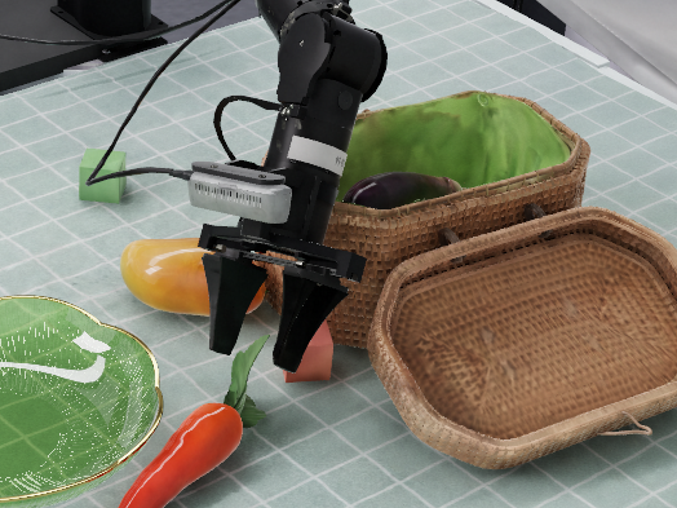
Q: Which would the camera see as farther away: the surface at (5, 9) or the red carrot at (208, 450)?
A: the surface at (5, 9)
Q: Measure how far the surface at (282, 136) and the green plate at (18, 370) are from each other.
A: 0.27 metres
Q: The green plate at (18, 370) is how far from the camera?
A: 1.59 metres
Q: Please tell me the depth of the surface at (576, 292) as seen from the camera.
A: 1.63 metres
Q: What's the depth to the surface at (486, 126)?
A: 1.78 metres
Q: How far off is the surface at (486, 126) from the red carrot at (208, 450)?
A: 0.44 metres
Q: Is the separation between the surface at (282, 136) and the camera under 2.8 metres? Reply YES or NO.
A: YES
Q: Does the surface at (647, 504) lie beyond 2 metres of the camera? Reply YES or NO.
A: NO
